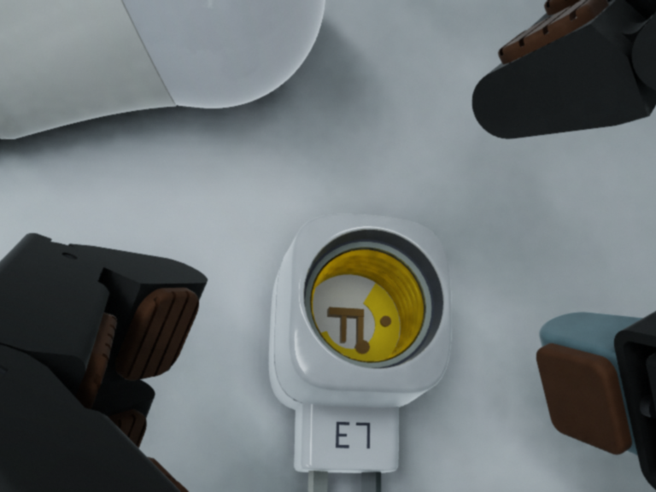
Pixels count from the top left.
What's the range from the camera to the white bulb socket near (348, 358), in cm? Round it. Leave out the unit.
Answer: 17
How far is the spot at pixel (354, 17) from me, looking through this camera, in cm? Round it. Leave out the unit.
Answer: 24
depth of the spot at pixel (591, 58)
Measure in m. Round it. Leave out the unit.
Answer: 0.11
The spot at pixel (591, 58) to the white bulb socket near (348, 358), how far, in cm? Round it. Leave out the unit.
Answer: 9
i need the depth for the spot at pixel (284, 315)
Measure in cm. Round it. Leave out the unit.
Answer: 17
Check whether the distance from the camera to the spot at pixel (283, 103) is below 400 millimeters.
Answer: Yes.
